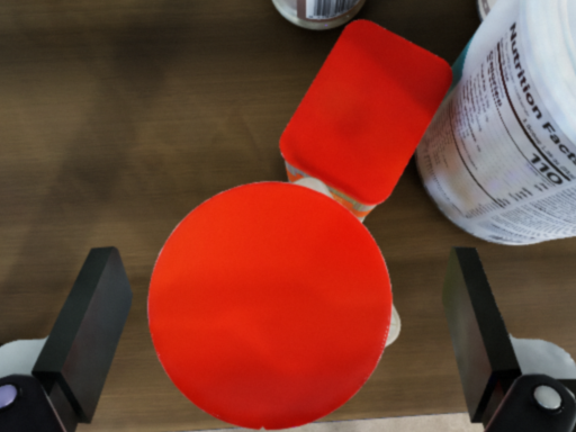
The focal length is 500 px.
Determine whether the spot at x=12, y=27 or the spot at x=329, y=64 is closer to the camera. the spot at x=329, y=64
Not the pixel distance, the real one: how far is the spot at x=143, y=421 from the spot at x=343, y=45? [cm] 20.1 cm
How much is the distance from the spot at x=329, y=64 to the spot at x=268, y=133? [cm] 8.4 cm
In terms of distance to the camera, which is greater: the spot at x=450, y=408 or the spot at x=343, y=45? the spot at x=450, y=408
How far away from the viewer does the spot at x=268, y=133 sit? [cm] 26.7 cm
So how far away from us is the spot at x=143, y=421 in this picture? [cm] 25.2 cm
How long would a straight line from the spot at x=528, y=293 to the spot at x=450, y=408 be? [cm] 7.1 cm
